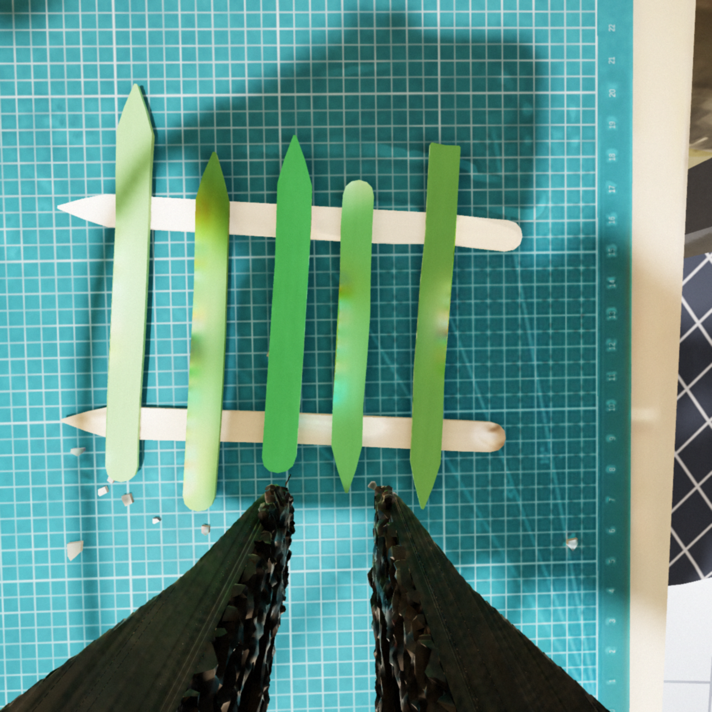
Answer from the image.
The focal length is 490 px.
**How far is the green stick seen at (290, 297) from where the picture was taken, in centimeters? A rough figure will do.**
15 centimeters from the camera.

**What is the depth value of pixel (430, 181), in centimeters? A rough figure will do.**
Maybe 15 centimeters.

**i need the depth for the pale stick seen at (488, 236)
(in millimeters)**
About 153 millimeters.

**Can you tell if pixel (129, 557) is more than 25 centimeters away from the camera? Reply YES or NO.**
NO

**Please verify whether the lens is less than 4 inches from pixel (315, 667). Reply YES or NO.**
NO

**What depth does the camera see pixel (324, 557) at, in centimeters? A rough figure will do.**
Its depth is about 16 centimeters.

